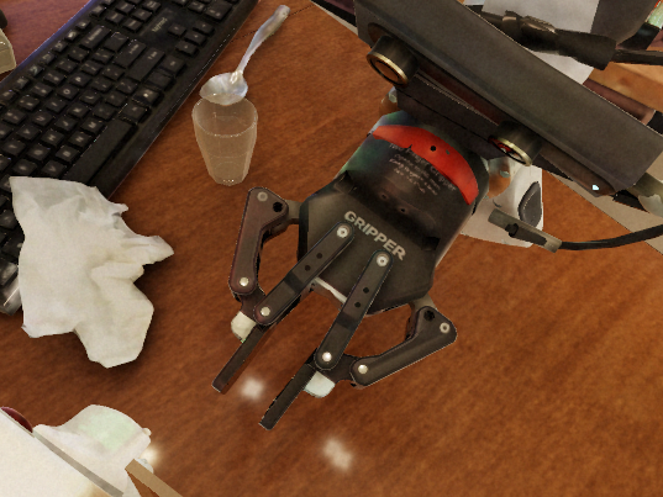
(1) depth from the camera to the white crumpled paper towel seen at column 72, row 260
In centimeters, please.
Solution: 35.4 centimeters
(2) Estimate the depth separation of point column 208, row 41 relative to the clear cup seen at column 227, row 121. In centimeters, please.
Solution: 10.2 centimeters
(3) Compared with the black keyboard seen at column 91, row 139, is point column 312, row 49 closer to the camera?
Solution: no
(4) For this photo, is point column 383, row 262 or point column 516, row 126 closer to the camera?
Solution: point column 516, row 126
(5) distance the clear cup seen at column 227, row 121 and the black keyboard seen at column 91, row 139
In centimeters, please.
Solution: 11.8 centimeters
